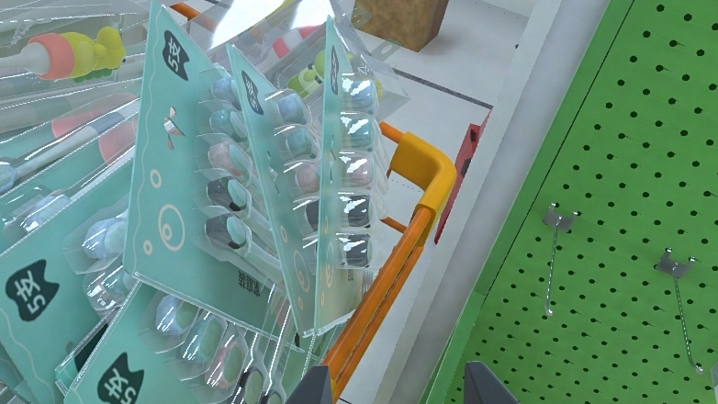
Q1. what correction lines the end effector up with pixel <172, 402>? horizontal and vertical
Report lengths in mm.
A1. Left 84 millimetres, down 104 millimetres

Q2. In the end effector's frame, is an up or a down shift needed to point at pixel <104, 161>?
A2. Down

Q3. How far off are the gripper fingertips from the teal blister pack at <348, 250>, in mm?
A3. Roughly 148 millimetres

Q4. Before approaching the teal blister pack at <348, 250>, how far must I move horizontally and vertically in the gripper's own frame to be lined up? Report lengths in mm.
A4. Left 14 millimetres, down 57 millimetres

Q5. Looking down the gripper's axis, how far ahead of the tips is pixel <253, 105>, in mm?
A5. Roughly 163 millimetres

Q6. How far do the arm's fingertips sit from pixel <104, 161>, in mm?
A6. Roughly 229 millimetres

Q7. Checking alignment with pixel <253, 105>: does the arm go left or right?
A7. Left

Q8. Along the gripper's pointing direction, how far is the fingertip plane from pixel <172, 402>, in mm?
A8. Roughly 96 millimetres

